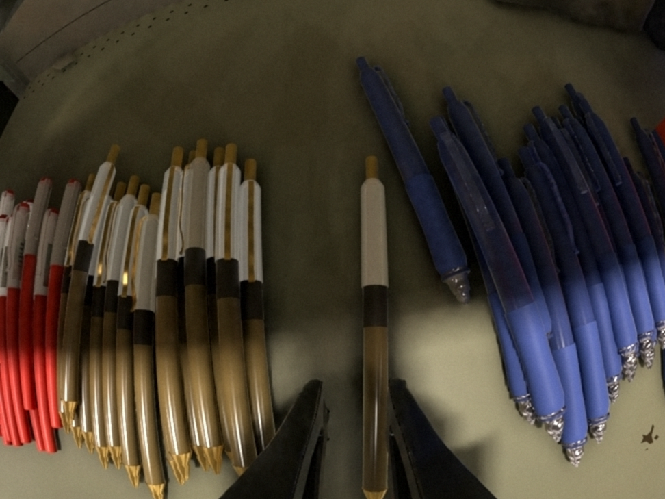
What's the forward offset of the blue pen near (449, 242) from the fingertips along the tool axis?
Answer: Estimated 0.042 m.
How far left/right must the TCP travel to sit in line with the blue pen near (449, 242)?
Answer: Approximately 0.035 m right.
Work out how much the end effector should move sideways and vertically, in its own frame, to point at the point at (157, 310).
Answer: The gripper should go 0.076 m left and 0.013 m up.
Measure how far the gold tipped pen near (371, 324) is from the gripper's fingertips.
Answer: Approximately 0.025 m.
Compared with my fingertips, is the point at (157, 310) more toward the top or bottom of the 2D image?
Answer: The point at (157, 310) is closer to the top edge than the fingertips.
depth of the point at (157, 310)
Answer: Somewhere near 0.107 m.
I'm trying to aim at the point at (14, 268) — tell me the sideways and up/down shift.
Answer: Correction is 0.194 m left and 0.021 m up.
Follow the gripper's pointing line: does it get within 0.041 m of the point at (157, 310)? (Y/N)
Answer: N
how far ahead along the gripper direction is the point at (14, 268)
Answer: Close to 0.030 m.
